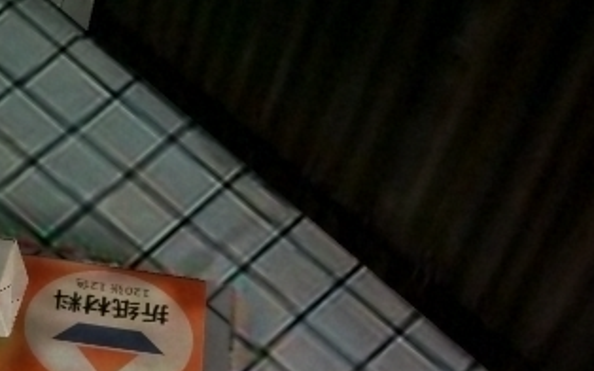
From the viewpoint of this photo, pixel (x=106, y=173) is 4.1 ft away.
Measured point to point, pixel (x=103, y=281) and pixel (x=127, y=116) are 0.6 ft apart.
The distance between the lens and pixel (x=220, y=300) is 3.9 ft.
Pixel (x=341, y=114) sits 4.5 ft from the camera.
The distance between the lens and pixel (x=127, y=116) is 4.1 ft.
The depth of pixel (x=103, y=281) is 3.7 ft.
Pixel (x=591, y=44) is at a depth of 3.8 ft.
